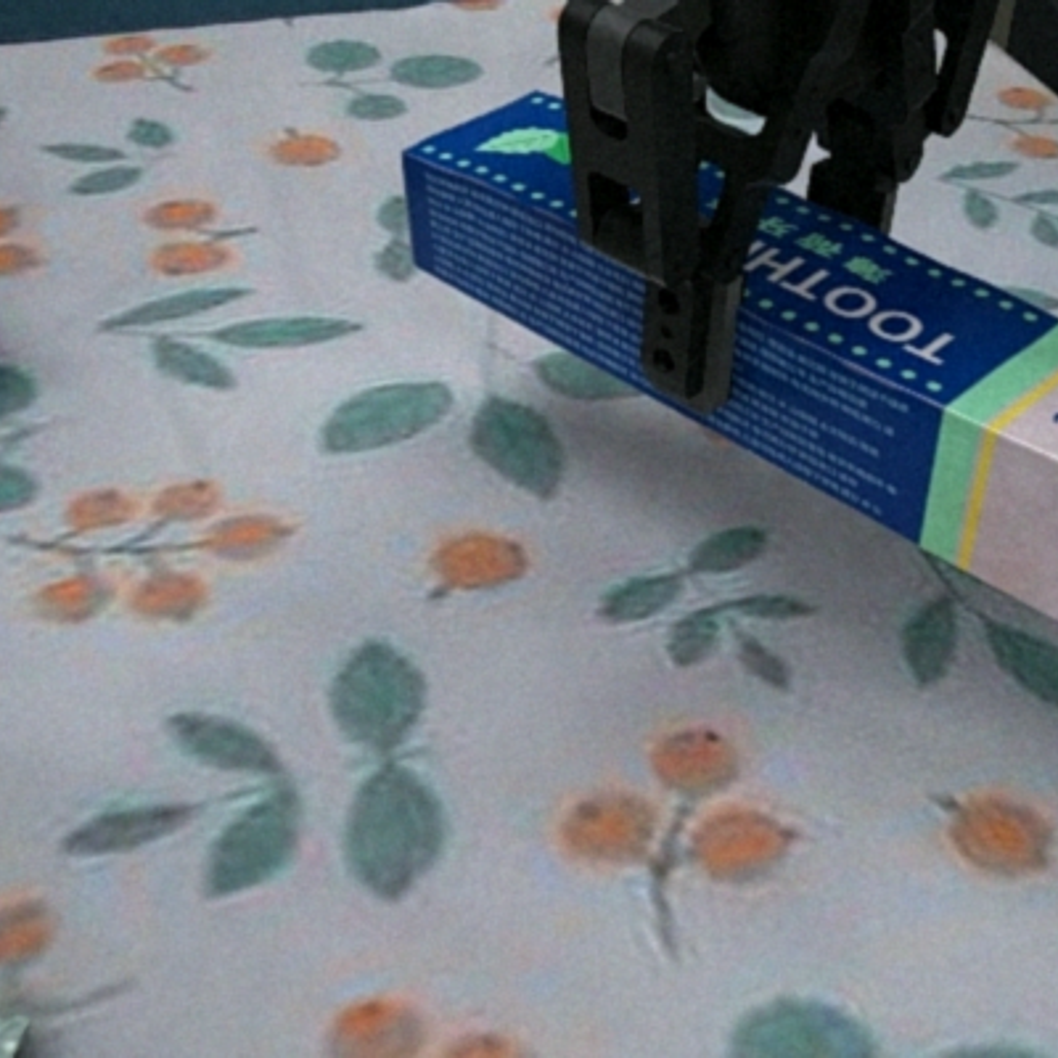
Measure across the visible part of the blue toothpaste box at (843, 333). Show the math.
Physical size ~ 6.1 cm
Edge pixels: (771, 462), (895, 241)
Size in pixels = sqrt((895 - 771)**2 + (462 - 241)**2) = 253 px
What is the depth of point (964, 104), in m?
0.42
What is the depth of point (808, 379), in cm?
37.6
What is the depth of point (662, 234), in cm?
34.0
